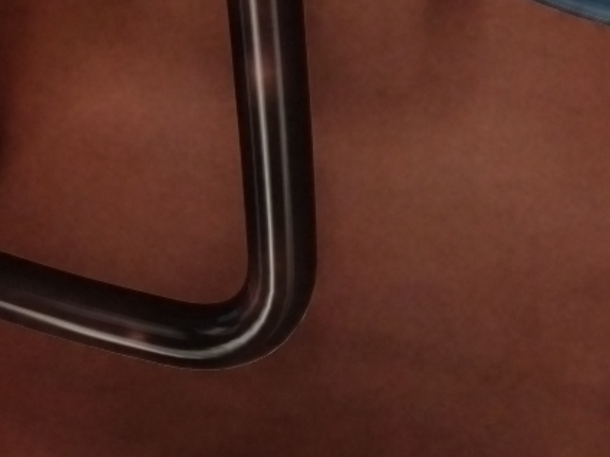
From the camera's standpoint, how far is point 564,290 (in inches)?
8.02

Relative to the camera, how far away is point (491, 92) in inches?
7.56

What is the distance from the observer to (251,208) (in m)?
0.163

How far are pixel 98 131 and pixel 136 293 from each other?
0.045m

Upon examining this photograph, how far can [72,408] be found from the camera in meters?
0.244

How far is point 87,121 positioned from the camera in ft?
0.702

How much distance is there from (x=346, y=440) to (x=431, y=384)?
0.019m

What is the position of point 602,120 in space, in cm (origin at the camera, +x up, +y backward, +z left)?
(1.4, -18.9, -3.7)

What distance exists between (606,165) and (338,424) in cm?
6.2

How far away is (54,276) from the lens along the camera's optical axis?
0.579ft

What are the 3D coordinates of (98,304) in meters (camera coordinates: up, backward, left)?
(-0.009, -0.175, 0.024)

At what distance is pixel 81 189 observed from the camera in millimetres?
221

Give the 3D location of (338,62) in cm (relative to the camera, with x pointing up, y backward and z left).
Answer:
(2.2, -19.7, -0.4)

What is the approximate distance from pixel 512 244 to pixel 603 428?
0.031m

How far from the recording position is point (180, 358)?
0.174m

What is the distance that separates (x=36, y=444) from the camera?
25.1 centimetres
